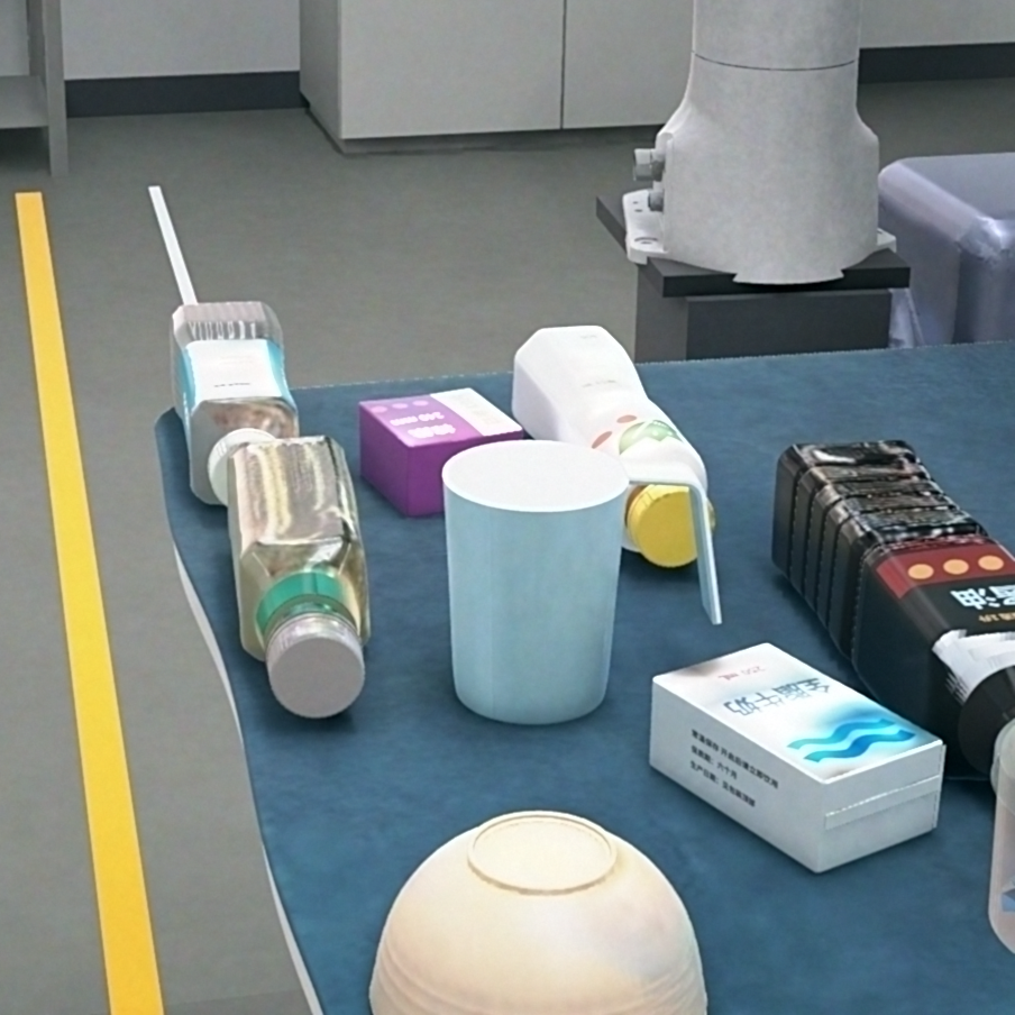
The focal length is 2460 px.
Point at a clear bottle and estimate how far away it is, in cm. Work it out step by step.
Location: (299, 532)
Edge pixels: (233, 558), (362, 544)
Span in the image = sqrt((362 - 233)**2 + (558 - 544)**2) = 130 px
True span ~ 6.1 cm
Depth = focal length * true span / span in the image = 2460 * 6.1 / 130 = 115.4 cm
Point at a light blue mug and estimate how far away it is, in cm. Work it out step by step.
Location: (545, 586)
Edge pixels: (576, 445), (590, 711)
Span in the image = sqrt((590 - 576)**2 + (711 - 445)**2) = 266 px
True span ~ 11.5 cm
Depth = focal length * true span / span in the image = 2460 * 11.5 / 266 = 106.4 cm
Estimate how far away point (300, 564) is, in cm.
107.8
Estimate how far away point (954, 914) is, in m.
0.912
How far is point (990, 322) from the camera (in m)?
1.714
